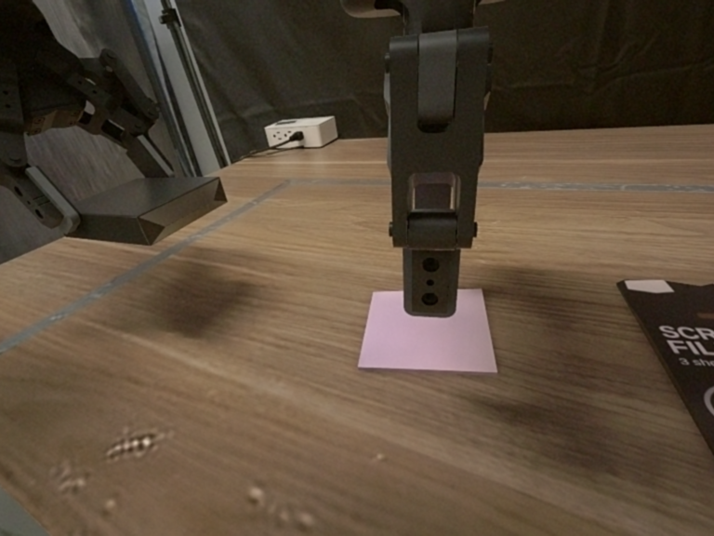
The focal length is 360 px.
more distant: the spot at pixel <602, 207> or the purple sticky note @ <442, 354>: The spot at pixel <602, 207>
the spot at pixel <415, 78> depth: 9.5 cm
depth order the white box @ <304, 128> vs the black flat box @ <169, 199> - farther: The white box
